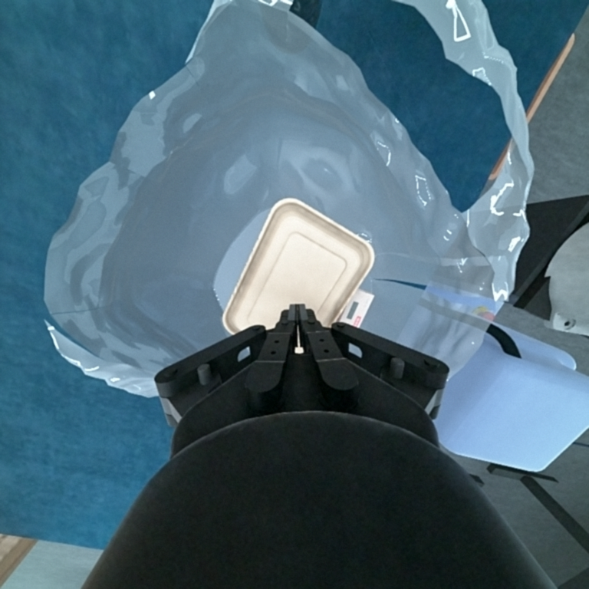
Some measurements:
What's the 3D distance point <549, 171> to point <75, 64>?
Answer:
61.6 inches
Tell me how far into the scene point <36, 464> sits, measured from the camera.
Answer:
13.9 inches
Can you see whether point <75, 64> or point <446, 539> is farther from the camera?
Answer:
point <75, 64>
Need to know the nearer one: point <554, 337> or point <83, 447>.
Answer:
point <83, 447>
